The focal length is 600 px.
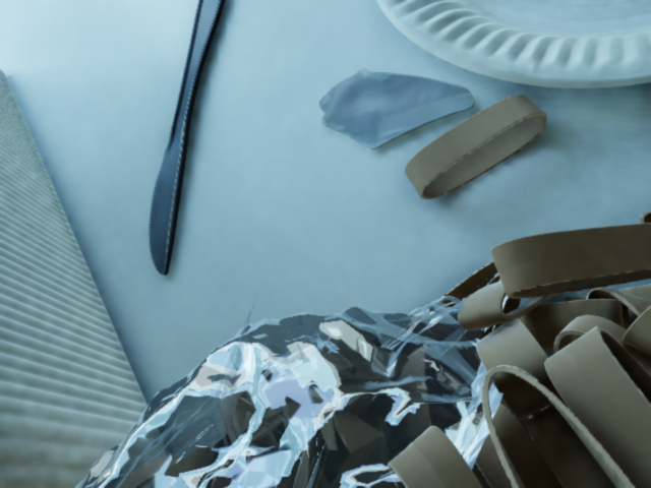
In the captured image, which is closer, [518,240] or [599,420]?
[599,420]

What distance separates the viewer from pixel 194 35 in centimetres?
34.3

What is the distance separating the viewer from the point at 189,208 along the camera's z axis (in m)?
0.293

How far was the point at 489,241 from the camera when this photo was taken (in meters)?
0.218

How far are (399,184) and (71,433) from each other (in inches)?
5.87

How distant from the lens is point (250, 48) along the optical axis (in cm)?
32.2

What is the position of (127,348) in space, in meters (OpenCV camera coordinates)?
(-0.090, 0.047, 0.274)

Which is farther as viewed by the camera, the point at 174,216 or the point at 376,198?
the point at 174,216

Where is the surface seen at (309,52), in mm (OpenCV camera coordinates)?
(-8, -95, 300)

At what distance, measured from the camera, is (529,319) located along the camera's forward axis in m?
0.182

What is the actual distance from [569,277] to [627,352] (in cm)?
3.0

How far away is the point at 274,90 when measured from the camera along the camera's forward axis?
300 mm

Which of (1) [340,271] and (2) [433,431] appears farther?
(1) [340,271]

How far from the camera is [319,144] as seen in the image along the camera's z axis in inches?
10.74

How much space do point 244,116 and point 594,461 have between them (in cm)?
23.2

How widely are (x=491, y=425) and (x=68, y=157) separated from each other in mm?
313

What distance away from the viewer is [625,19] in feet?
0.752
